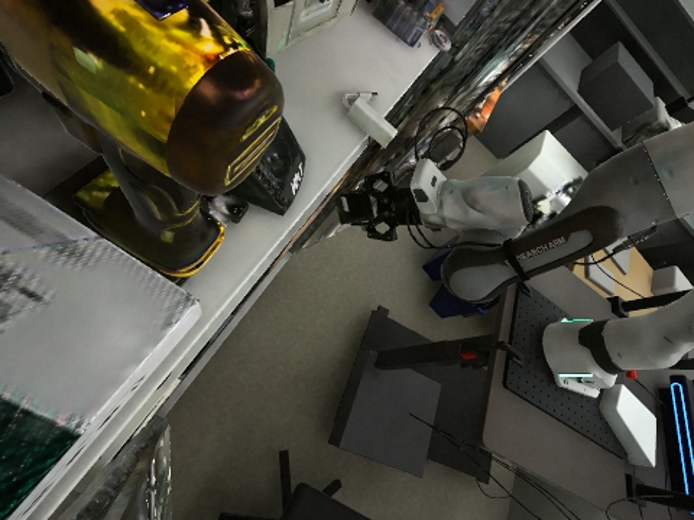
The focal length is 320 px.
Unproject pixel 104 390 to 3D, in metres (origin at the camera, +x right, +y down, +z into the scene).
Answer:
(-0.129, 0.071, 0.188)

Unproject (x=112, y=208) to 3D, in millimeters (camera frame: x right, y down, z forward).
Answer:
(-165, -37, 247)

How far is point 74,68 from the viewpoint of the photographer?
11.0 centimetres

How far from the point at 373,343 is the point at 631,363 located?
1.233 metres

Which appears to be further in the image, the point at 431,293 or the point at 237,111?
the point at 431,293

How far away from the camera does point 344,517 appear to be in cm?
106.0

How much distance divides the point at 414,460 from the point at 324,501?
60.8 cm

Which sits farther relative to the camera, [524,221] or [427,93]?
[427,93]

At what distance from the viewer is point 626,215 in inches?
14.82

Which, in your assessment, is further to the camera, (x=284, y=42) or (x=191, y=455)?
(x=191, y=455)

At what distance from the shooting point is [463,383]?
1.900 m

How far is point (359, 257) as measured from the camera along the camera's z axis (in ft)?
6.597

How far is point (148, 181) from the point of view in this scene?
0.181 m

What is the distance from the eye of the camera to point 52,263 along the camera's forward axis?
19.5 centimetres

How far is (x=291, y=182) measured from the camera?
1.158 feet

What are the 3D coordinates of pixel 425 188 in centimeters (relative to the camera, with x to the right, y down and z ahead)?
(13.5, -11.9, 52.6)

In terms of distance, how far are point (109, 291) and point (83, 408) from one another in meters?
0.062

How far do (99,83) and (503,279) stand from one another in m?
0.487

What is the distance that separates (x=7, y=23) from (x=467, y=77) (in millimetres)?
867

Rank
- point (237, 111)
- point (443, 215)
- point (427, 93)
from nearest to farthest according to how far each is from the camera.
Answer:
point (237, 111)
point (443, 215)
point (427, 93)

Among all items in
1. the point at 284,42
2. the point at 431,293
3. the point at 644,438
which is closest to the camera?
the point at 284,42

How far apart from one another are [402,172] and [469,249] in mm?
964

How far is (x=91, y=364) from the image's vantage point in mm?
189
